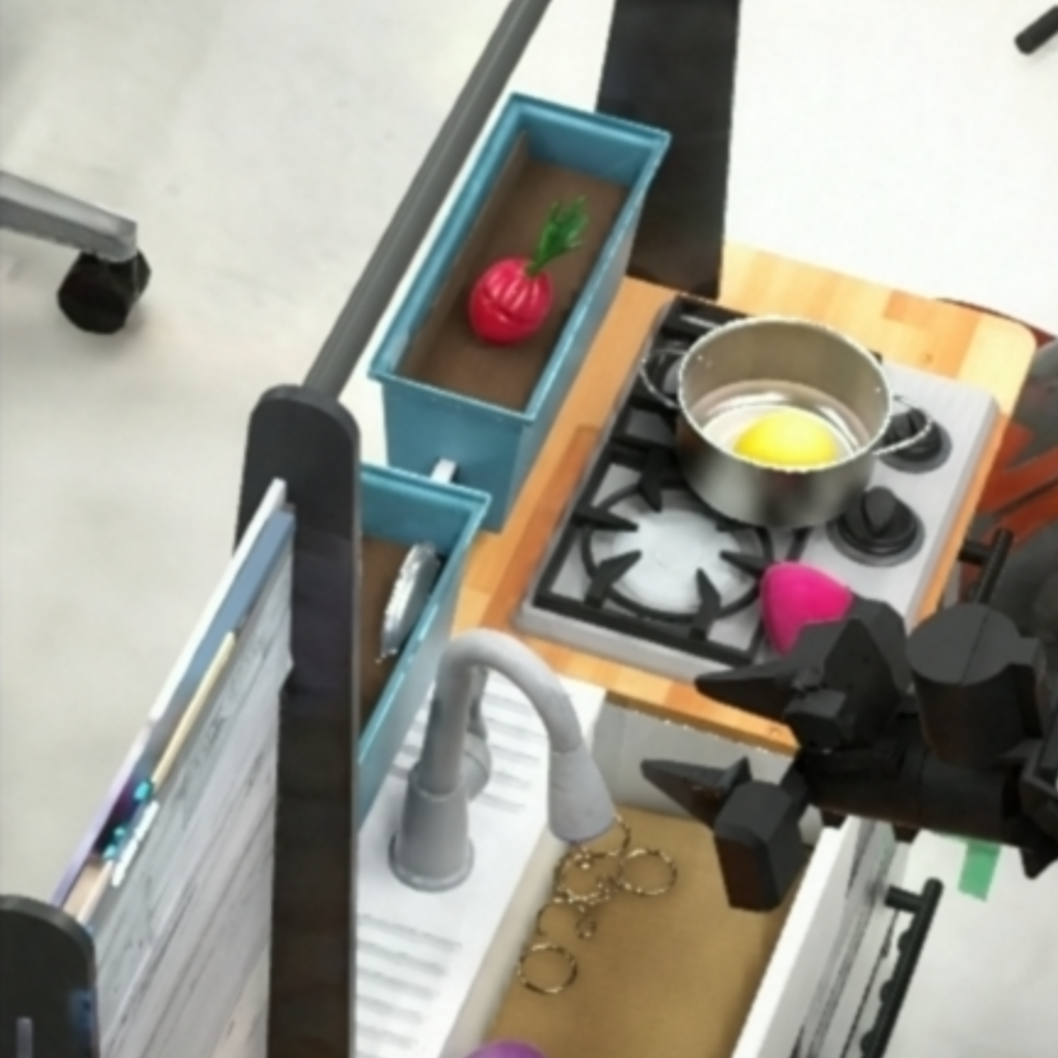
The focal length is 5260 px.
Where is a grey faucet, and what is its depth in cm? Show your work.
Pixel: (414, 861)
Edge pixels: (400, 815), (468, 827)
Apparent size = sqrt((468 - 400)^2 + (827 - 815)^2) = 69 px
Real size: about 3.9 cm
Depth = focal length * real size / apparent size = 5260 * 3.9 / 69 = 297.3 cm
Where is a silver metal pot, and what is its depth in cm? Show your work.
Pixel: (717, 404)
Edge pixels: (704, 337), (856, 500)
Apparent size = sqrt((856 - 704)^2 + (500 - 337)^2) = 223 px
Real size: about 13.7 cm
Depth = focal length * real size / apparent size = 5260 * 13.7 / 223 = 323.1 cm
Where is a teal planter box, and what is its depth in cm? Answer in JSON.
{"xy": [507, 465], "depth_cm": 304.6}
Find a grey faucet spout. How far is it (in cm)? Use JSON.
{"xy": [443, 741], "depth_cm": 288.6}
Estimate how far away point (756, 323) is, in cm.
318.3
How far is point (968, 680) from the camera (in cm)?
259.9
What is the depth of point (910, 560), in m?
3.166
